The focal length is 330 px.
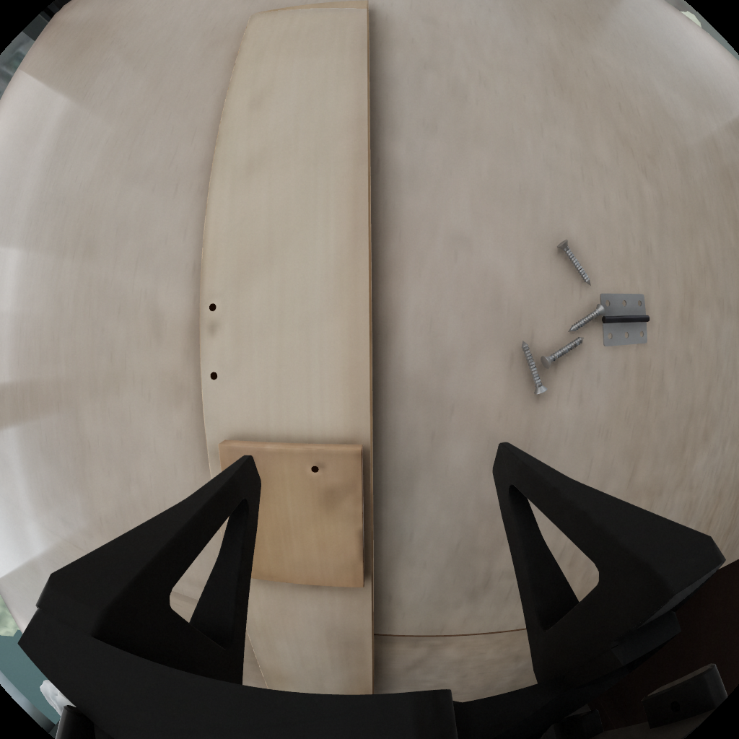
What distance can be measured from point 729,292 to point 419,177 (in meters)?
0.26

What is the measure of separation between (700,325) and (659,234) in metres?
0.07

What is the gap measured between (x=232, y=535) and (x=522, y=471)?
89 mm

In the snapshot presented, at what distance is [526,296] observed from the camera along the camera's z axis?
0.16 m

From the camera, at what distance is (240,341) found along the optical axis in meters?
0.15

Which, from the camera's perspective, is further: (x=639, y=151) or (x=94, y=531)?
(x=94, y=531)

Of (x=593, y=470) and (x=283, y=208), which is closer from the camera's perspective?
(x=283, y=208)

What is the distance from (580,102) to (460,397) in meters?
0.22

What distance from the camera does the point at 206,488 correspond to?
0.08 meters

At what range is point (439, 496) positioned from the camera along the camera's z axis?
16.5 centimetres

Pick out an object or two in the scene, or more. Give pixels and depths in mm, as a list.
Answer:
- small hinge (613, 325): 154 mm

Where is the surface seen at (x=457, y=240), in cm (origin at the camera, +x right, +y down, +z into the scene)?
(4.4, -6.4, 15.4)

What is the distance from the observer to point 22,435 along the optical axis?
0.563 ft

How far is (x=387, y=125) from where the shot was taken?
0.15 m

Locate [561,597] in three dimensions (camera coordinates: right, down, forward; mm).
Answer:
(57, 67, 71)

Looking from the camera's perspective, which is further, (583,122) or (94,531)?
(94,531)

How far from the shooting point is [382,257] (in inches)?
6.14

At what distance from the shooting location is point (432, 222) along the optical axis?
0.15 m
